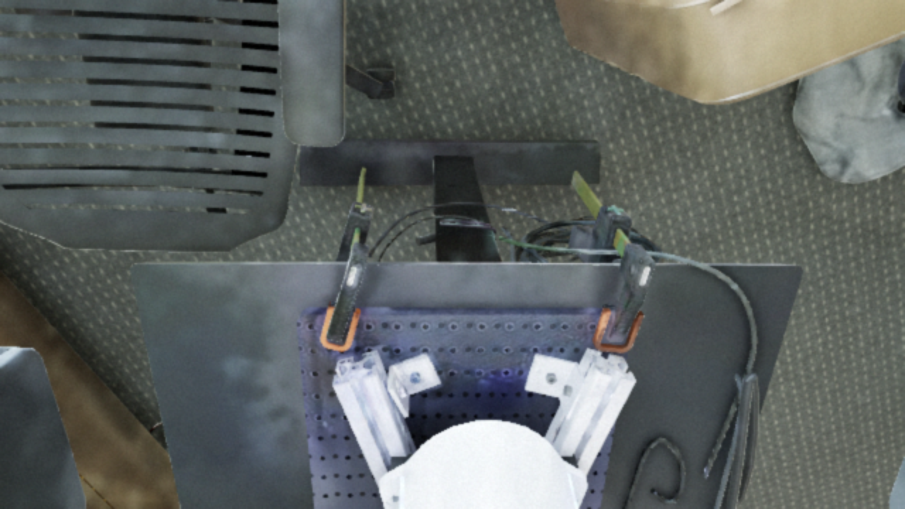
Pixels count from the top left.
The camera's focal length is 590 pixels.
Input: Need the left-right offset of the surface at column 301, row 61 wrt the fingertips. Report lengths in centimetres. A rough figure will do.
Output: Left by 12 cm
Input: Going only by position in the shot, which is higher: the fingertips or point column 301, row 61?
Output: Point column 301, row 61
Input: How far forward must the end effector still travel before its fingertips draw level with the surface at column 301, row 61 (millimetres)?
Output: 430 mm
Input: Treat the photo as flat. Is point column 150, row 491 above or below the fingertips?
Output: Below
